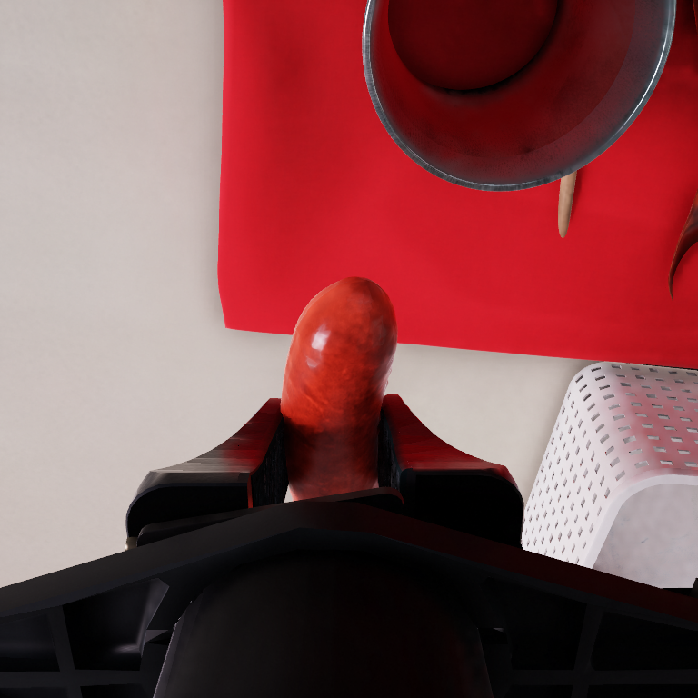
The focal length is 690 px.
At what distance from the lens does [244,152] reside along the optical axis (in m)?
0.244

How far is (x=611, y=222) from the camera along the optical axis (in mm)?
278

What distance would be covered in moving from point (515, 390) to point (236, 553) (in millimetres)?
243

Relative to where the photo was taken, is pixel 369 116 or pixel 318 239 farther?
pixel 318 239

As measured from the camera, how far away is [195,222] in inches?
11.41

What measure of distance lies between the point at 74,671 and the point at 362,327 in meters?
0.092

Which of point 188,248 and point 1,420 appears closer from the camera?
point 188,248

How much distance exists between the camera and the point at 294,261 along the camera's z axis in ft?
0.913

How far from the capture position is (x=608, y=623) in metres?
0.125

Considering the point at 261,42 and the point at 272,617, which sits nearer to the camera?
the point at 272,617

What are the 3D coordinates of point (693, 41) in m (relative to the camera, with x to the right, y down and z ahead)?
(0.121, -0.108, 0.242)

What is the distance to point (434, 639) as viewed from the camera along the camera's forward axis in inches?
4.05

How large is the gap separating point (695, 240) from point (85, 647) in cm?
26.3

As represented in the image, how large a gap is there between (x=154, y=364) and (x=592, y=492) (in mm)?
205

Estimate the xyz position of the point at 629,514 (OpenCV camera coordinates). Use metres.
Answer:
(0.153, 0.090, 0.376)

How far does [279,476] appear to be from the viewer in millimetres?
185

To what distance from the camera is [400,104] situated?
0.654 feet
